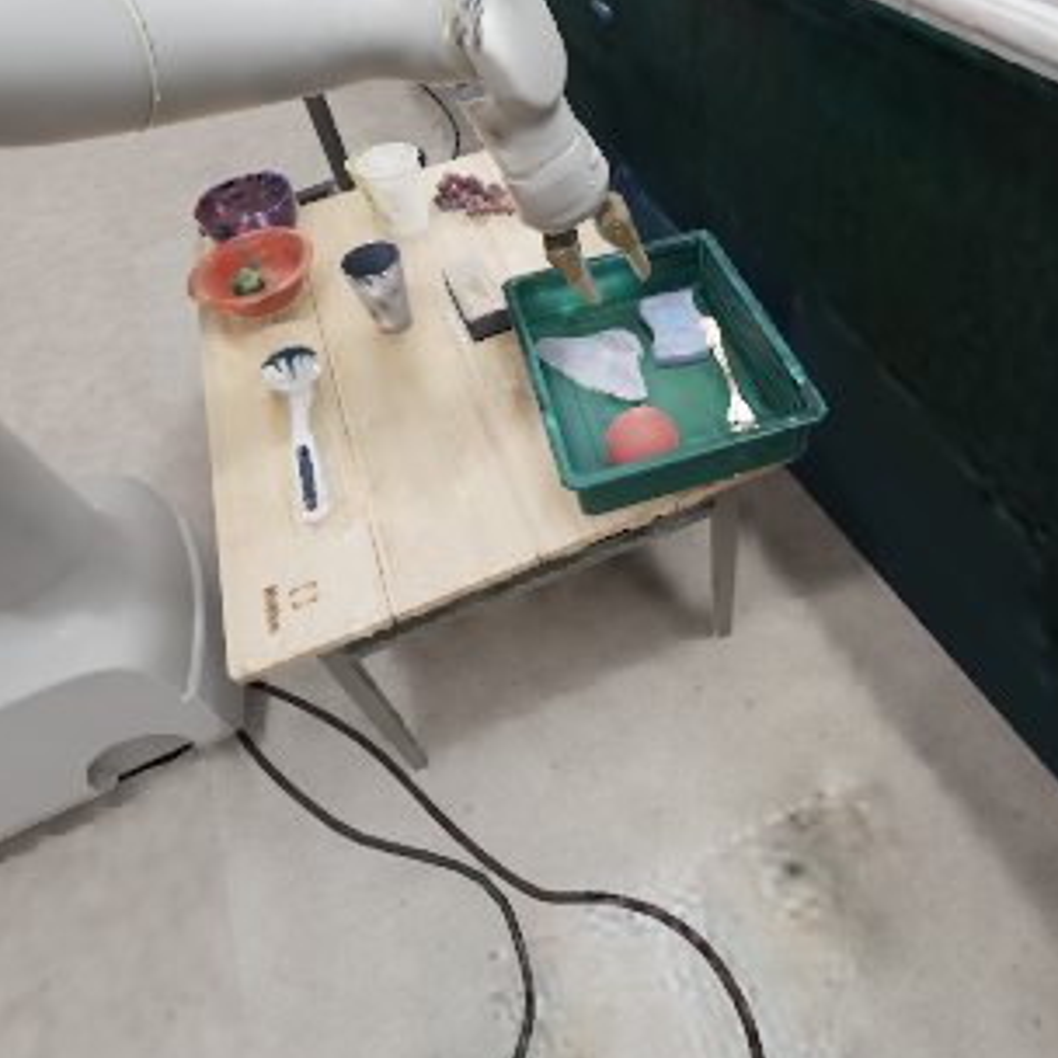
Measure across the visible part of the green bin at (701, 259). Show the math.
Real size: about 26.5 cm
Edge pixels: (536, 402), (778, 330)
Size in the image = sqrt((778 - 536)^2 + (402 - 330)^2) = 252 px
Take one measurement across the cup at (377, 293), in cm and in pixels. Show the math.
Real size: about 11.3 cm
Edge pixels: (367, 244), (386, 333)
Size in the image = sqrt((386 - 367)^2 + (333 - 244)^2) = 91 px
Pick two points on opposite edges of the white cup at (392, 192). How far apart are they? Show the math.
Real size: about 12.8 cm
Edge pixels: (383, 146), (401, 236)
Size in the image = sqrt((401 - 383)^2 + (236 - 146)^2) = 92 px
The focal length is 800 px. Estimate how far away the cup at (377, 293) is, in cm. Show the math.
Depth = focal length * real size / size in the image = 800 * 11.3 / 91 = 99.3 cm
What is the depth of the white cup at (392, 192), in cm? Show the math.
Depth = focal length * real size / size in the image = 800 * 12.8 / 92 = 111.3 cm
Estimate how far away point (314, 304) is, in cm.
109.6
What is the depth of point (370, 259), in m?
1.005
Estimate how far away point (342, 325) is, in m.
1.057
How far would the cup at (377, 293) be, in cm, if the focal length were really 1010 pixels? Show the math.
Depth = focal length * real size / size in the image = 1010 * 11.3 / 91 = 125.4 cm
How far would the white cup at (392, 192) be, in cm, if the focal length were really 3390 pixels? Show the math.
Depth = focal length * real size / size in the image = 3390 * 12.8 / 92 = 471.7 cm
